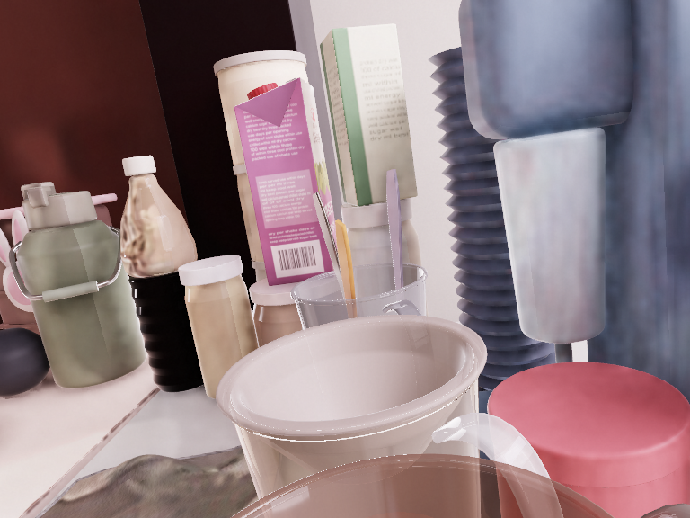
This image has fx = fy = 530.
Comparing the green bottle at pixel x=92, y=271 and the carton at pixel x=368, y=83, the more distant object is the green bottle.
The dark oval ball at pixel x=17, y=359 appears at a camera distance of 64.0 cm.
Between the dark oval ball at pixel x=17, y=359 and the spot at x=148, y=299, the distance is 20.8 cm.
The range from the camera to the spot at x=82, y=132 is 89.5 cm.
